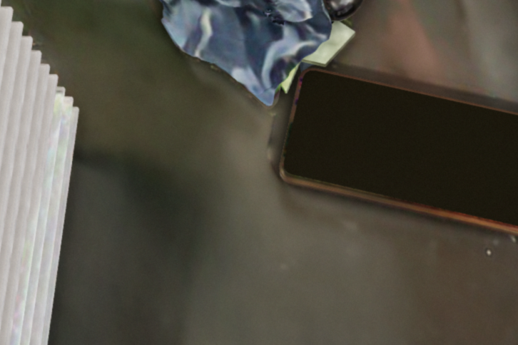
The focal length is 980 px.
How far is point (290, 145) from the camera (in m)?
0.682
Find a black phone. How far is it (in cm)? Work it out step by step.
Pixel: (496, 162)
Edge pixels: (420, 213), (446, 96)
Apparent size = sqrt((446 - 420)**2 + (213 - 96)**2) = 120 px
Actual size ~ 8.6 cm
Depth = focal length * actual size / apparent size = 980 * 8.6 / 120 = 70.2 cm
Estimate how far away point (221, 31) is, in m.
0.712
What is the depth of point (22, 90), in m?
0.563
